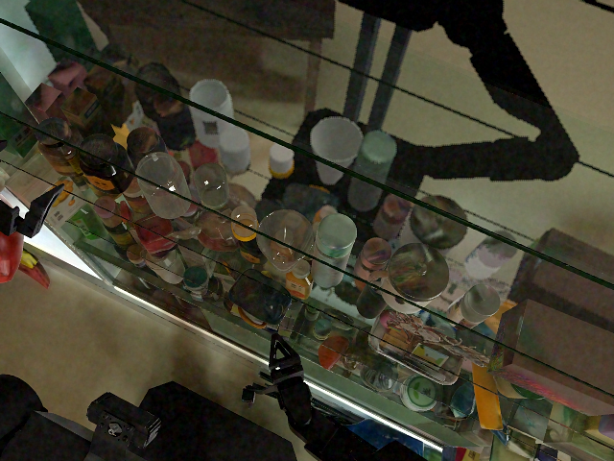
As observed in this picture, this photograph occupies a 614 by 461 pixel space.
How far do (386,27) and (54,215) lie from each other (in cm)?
99.0

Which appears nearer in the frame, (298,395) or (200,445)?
(298,395)

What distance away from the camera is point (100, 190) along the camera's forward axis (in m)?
1.02

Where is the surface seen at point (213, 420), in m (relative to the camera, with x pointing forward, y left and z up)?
(1.791, 0.333, -0.674)

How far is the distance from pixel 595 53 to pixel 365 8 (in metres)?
0.22

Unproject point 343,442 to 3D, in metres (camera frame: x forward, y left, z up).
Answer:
(0.967, -0.071, -0.406)

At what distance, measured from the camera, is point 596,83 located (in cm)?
47.9

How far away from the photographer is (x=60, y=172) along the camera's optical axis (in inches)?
40.31

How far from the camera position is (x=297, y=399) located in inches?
40.14

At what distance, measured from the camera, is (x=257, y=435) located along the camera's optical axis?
177.9 centimetres

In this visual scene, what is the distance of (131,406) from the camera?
69.5cm

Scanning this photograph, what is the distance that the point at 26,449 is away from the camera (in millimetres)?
689

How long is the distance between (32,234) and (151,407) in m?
1.25

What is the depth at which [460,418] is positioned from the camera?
4.356 feet

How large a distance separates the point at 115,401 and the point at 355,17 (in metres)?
0.58

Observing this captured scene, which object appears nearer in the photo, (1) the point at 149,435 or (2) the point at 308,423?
(1) the point at 149,435

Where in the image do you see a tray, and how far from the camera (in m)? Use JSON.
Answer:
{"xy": [374, 345], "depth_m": 1.190}
